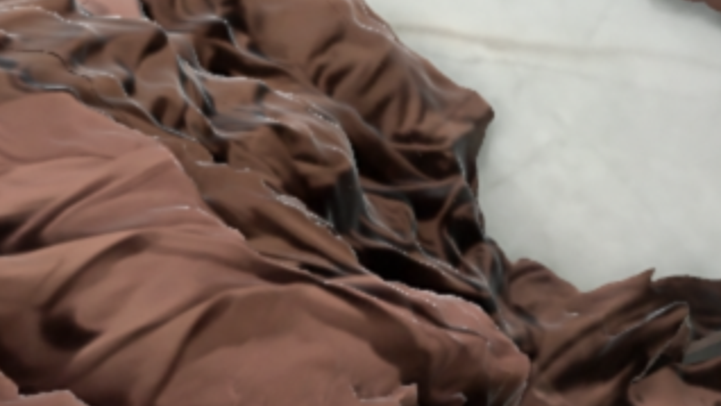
Q: Camera distance of the surface at x=474, y=275?
1) 1.5 m
2) 2.4 m
3) 0.9 m
A: 1
Q: Calculate the distance from the surface at x=452, y=130 to the surface at x=533, y=295. Report lengths in meters. Roughly is fine.
A: 0.1 m
Q: Distance, the surface at x=474, y=275 to the surface at x=7, y=327?
1) 0.2 m
2) 0.3 m
3) 0.1 m
A: 2
Q: Please identify which of the surface at x=143, y=343 and the surface at x=452, y=130 is nearest the camera.
1) the surface at x=143, y=343
2) the surface at x=452, y=130
A: 1
Q: what is distance of the surface at x=533, y=295 to the camera
1) 1.5 m
2) 0.8 m
A: 1
Q: What's the distance from my viewpoint to the surface at x=103, y=105?
1) 0.8 m
2) 0.5 m
3) 2.3 m
4) 1.4 m
A: 4
Q: please estimate depth for the surface at x=7, y=327
1) 1.8 m
2) 1.3 m
3) 0.9 m
4) 0.7 m
A: 2
Q: depth from camera for the surface at x=28, y=5
1) 1.5 m
2) 1.0 m
3) 0.7 m
A: 1
